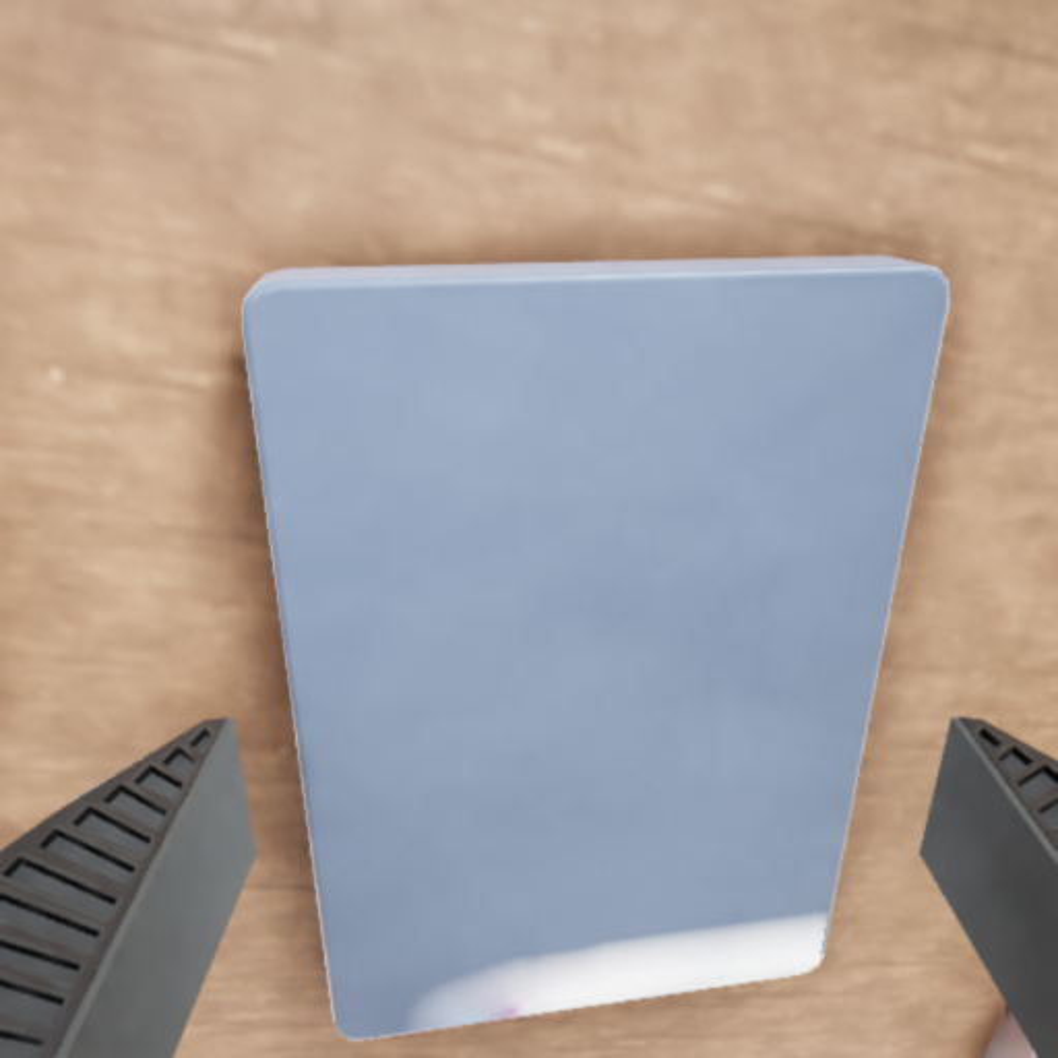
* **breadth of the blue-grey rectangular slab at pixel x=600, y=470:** 10cm
